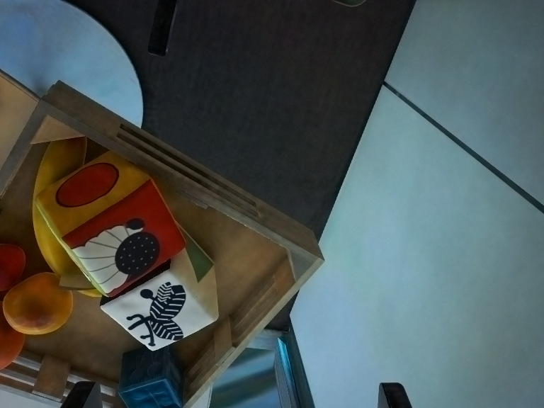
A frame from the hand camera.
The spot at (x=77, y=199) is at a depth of 37.6 cm.
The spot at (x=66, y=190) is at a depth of 38.8 cm.
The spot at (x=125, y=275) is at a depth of 39.1 cm.
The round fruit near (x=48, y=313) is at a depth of 44.9 cm.
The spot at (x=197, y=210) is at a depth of 48.2 cm.
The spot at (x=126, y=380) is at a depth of 52.8 cm.
